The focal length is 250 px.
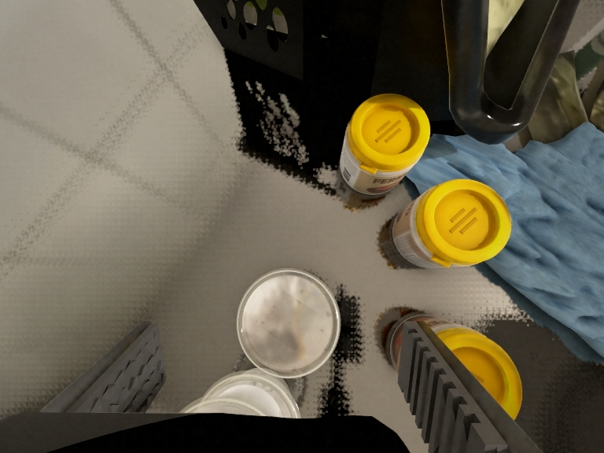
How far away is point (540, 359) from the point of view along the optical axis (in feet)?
0.638

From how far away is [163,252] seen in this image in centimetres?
22.7

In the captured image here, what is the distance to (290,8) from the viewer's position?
17.3 centimetres

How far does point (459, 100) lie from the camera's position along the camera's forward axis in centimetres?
15.9

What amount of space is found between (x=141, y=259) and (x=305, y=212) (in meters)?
0.153

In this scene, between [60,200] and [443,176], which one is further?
[60,200]

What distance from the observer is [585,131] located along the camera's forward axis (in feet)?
0.673

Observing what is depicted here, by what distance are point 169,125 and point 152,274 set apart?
145 mm

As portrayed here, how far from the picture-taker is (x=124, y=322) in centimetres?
21.8

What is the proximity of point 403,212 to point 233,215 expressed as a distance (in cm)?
14.4

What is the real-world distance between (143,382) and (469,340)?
0.159m

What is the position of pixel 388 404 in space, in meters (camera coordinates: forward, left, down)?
(0.195, -0.066, 0.136)

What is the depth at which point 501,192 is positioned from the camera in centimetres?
18.9

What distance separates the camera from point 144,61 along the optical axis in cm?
26.6

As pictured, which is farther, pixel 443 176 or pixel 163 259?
pixel 163 259

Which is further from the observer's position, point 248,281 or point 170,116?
point 170,116

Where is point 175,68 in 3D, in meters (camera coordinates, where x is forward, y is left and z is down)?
(0.263, 0.130, -0.164)
